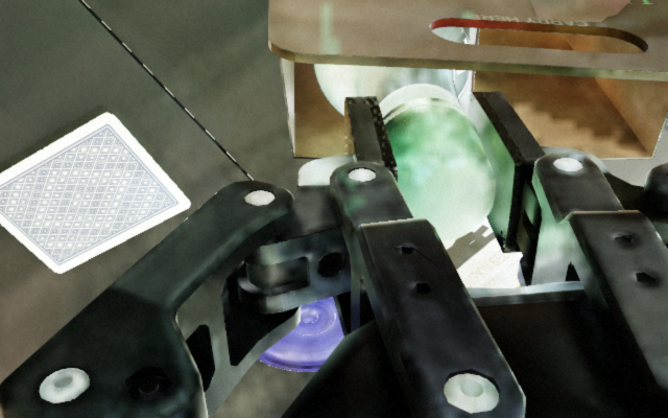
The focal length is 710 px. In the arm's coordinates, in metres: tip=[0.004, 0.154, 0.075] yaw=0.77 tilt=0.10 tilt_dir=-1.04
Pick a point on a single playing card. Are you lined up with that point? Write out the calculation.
Single playing card: at (109, 200)
Going straight down, the gripper lands at: (417, 121)
Offset right in the image ≈ -0.125 m
Offset up in the image ≈ -0.119 m
Image right, in the arm's axes = (cos(yaw), sin(yaw)) = (cos(0.77), sin(0.77)) = (0.718, 0.696)
Image up, in the arm's axes = (-sin(yaw), cos(yaw)) = (-0.696, 0.718)
Move = offset right · image right + offset up · image up = -0.125 · (0.718, 0.696) + (-0.119) · (-0.696, 0.718) = (-0.007, -0.172) m
Goal = tip + move = (0.004, 0.154) + (-0.007, -0.172) = (-0.003, -0.018) m
Length of the move = √((-0.007)² + (-0.172)²) = 0.172 m
Lined up (within 0.02 m)? 0.172 ≥ 0.02, so no
